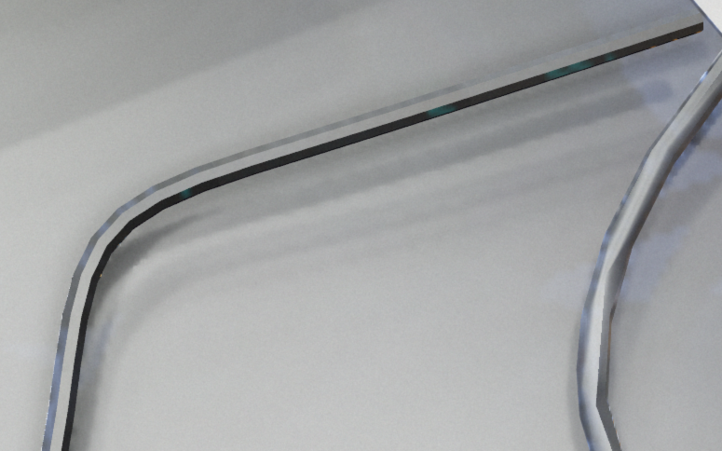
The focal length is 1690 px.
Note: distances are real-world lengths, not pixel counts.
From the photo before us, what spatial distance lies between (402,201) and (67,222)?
0.055m

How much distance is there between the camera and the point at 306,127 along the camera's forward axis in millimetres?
283

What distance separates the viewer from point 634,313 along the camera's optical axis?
0.270 meters

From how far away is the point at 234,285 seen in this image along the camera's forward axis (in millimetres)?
268

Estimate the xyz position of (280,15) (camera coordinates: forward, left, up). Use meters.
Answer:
(0.294, 0.014, 0.037)

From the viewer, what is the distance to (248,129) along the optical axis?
0.282m

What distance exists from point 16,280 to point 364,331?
5.6 centimetres

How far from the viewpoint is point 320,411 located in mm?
259

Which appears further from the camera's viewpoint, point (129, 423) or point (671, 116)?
point (671, 116)

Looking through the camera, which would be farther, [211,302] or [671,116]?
[671,116]

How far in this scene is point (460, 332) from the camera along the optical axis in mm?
266

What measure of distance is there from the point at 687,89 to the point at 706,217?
0.99 inches

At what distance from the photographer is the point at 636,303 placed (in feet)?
0.887

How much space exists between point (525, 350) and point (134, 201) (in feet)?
0.215

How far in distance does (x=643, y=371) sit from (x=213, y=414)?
0.221ft

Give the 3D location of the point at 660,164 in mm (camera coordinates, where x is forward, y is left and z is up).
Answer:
(271, -48, 10)

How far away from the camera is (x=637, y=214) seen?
267mm

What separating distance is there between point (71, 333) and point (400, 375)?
5.1 cm

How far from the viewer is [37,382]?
0.258 metres

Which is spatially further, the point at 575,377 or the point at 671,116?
the point at 671,116

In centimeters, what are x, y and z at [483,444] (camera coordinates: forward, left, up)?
(25.7, -1.9, -3.3)
